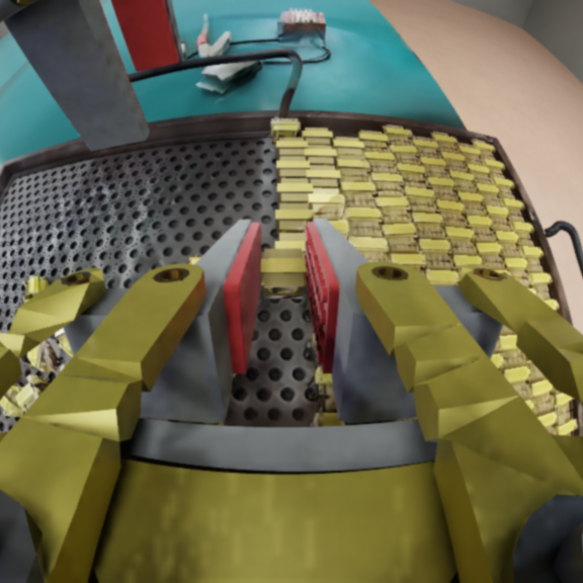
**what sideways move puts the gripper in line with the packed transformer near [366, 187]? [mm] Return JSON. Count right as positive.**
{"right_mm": 42}

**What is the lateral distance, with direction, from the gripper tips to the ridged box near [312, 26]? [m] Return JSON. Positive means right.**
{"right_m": 0.028}

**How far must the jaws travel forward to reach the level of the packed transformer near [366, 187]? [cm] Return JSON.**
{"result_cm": 5.1}

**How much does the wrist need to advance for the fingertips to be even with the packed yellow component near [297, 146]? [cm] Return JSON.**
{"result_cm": 7.2}

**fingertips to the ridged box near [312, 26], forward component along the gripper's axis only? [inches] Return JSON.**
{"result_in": 8.2}

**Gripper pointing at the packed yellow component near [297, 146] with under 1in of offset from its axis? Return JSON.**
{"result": false}

